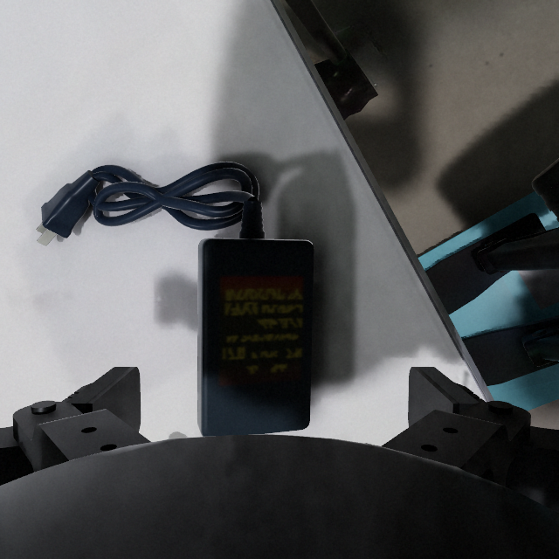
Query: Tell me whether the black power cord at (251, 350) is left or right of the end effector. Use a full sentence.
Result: Relative to the gripper, the black power cord at (251, 350) is on the left.
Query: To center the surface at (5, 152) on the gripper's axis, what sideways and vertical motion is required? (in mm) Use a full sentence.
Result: The in-plane displacement from the gripper axis to the surface at (5, 152) amounts to 183 millimeters left and 111 millimeters up.
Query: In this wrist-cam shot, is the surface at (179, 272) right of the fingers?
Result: Nope.
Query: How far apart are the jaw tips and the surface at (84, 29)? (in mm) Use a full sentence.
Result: From the fingertips, the distance to the surface at (84, 29) comes to 253 millimeters.
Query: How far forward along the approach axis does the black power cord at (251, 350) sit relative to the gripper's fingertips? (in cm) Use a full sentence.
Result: The gripper's remaining advance to be level with the black power cord at (251, 350) is 5.2 centimeters.
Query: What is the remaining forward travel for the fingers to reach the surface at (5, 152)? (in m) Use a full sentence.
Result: Moving straight along its axis, the tool tip reaches the level of the surface at (5, 152) after 0.169 meters.
